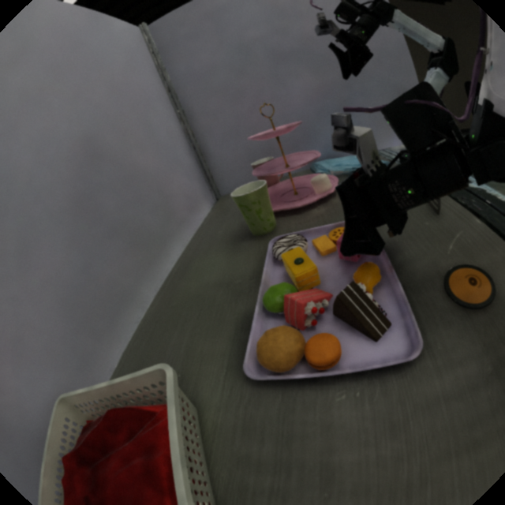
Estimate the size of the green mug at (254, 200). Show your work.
Physical size ≈ 13.2 cm
Edges: (246, 183), (270, 231)
Apparent size = √((270 − 246)² + (231 − 183)²) = 54 px
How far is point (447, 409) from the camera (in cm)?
12.3
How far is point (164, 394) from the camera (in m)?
0.221
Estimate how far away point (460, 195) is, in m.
0.363
